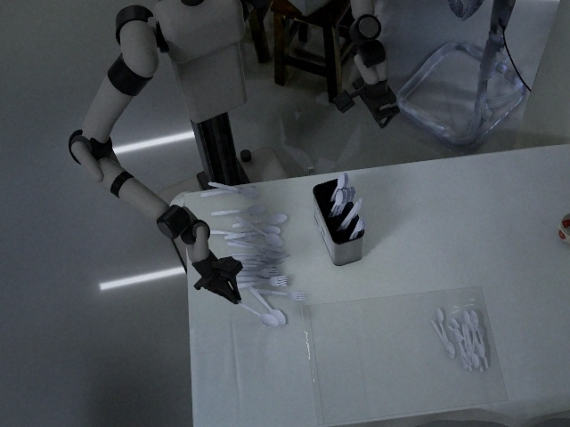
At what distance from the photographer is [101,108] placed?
1876mm

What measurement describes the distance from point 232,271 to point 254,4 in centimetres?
64.3

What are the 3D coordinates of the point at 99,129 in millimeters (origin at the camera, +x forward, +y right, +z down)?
(1906, -436, -198)

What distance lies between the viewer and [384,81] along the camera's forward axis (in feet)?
6.420

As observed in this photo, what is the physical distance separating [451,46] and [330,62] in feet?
1.943

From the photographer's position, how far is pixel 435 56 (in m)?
3.340

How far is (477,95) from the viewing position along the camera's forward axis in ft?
10.258

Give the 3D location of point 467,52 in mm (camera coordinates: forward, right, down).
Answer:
(3357, 751, -667)

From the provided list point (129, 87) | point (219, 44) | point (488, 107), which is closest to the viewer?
point (129, 87)

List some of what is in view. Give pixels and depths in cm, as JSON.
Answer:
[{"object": "stool", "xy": [326, 16], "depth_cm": 294.3}, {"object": "pedestal fan", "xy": [476, 134], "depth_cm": 313.7}, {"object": "clear plastic bag", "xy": [448, 342], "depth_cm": 198.5}]

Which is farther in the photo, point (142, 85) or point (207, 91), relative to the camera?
point (207, 91)

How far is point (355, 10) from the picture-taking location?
189.0 cm

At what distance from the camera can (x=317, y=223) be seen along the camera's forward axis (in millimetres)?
2180

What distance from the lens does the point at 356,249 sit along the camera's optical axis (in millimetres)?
2065

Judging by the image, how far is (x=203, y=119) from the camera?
2.205m

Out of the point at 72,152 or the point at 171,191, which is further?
the point at 171,191

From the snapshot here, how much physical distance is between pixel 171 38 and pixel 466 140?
1582 mm

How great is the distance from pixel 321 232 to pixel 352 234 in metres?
0.127
